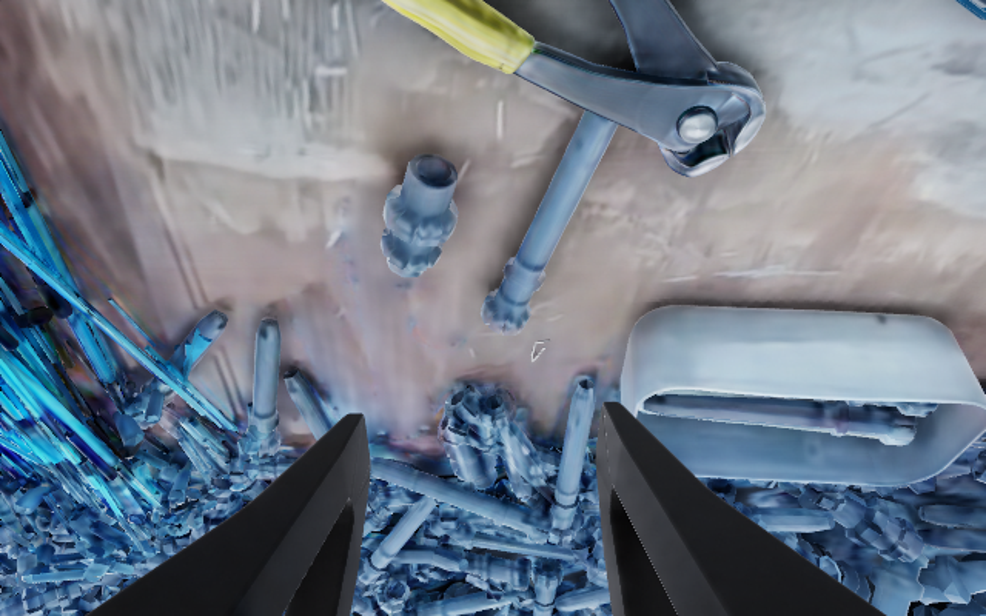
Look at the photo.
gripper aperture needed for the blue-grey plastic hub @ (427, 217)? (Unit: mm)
23 mm
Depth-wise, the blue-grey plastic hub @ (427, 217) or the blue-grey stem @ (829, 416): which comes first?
the blue-grey plastic hub
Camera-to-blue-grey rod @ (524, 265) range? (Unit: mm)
217 mm
